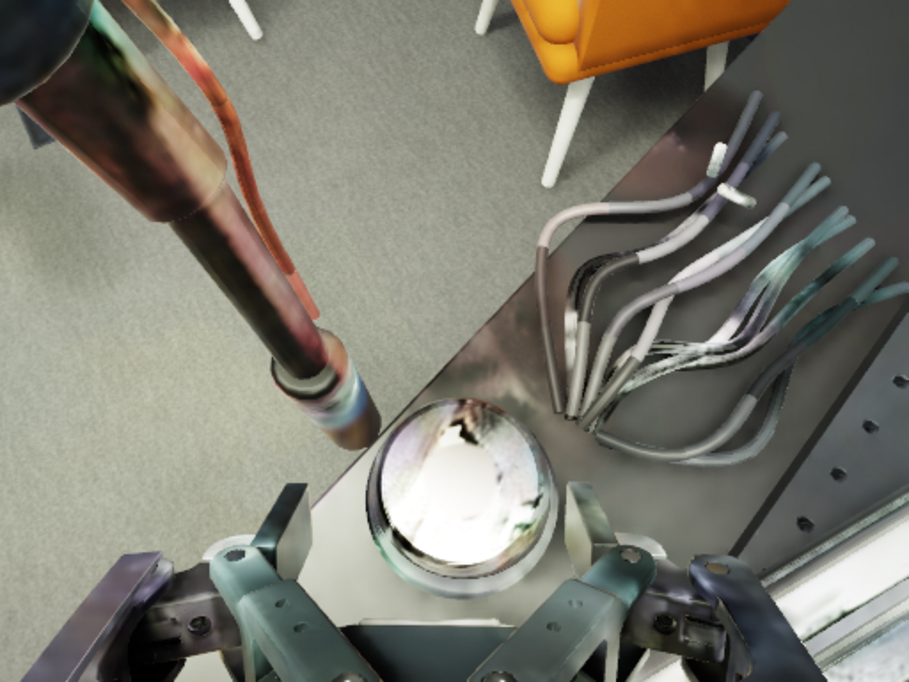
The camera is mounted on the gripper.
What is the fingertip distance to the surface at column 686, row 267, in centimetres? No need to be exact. 17 centimetres.
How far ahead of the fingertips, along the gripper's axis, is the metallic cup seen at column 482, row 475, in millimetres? 6 millimetres.
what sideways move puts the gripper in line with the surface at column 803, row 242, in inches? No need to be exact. 7 inches right.
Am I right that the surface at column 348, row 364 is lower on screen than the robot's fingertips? No.
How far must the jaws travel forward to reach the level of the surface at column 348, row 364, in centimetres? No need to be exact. 5 centimetres.
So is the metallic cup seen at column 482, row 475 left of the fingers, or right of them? Right.
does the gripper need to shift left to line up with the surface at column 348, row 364 Yes.
